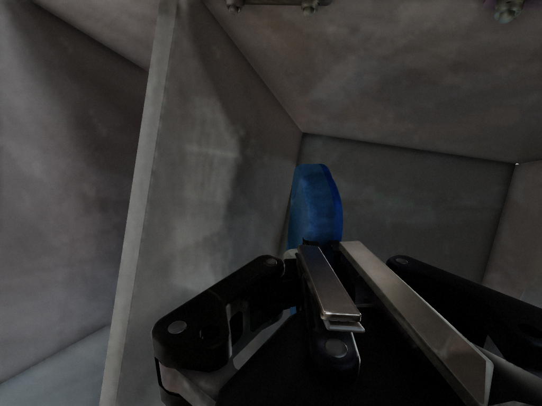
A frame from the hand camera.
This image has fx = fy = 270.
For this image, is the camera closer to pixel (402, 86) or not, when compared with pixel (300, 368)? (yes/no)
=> no
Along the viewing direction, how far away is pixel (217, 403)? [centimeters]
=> 6.2
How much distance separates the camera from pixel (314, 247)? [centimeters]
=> 12.0
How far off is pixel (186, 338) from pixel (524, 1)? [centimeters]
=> 14.2
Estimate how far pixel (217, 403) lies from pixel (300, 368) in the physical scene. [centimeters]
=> 2.1
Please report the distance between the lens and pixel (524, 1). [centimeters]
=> 8.3
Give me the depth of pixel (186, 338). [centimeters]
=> 7.4
